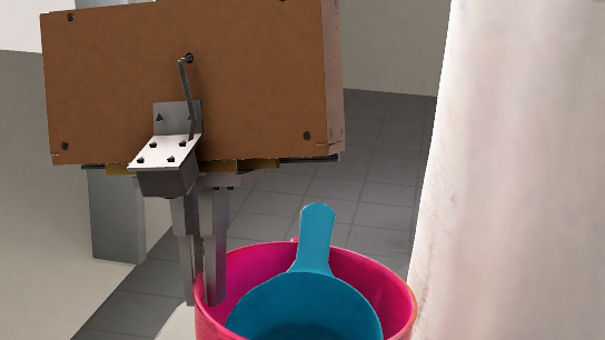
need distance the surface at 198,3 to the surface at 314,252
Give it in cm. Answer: 16.0
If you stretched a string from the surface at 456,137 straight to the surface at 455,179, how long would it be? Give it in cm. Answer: 2.9
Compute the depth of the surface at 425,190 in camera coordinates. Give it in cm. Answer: 55.9
